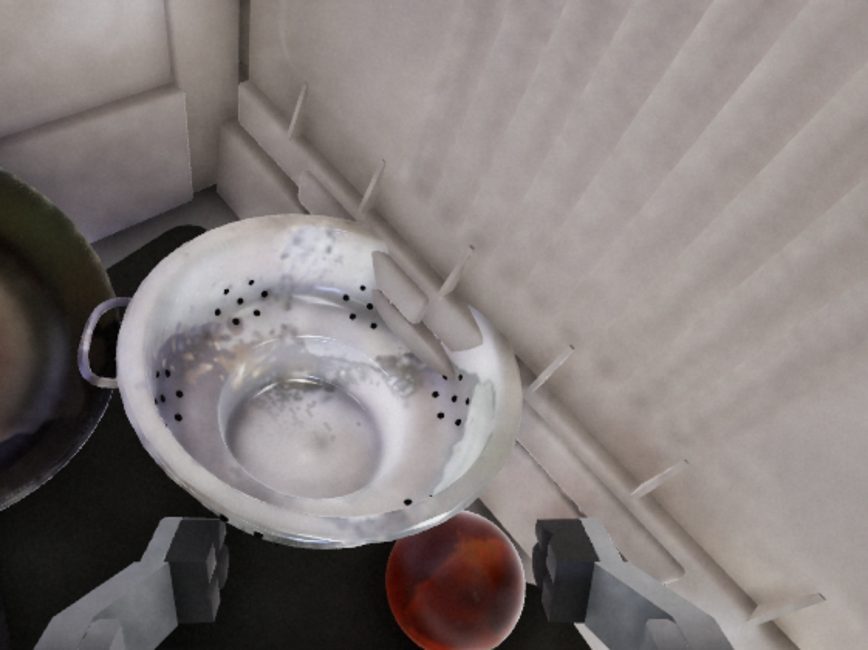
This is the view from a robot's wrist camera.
Input: How far laterally do the gripper fingers have to travel to be aligned with the small colander at 307,358 in inches? A rough figure will do.
Output: left 1 inch
Input: How far to the left or right of where the gripper is pointing is point 61,304 in inches? A rough figure will do.
Output: left 3 inches
Input: How much does the wrist need to advance for the fingertips to be even with the small colander at 307,358 in inches? A rough figure will do.
Output: 2 inches
Input: Estimate the straight-line distance from the gripper tips to point 3,554. Use inches. A rough figure will do.
Output: 4 inches
Input: Lateral shift needed to align the end effector with point 84,314 in inches? A rough figure will do.
Output: left 3 inches
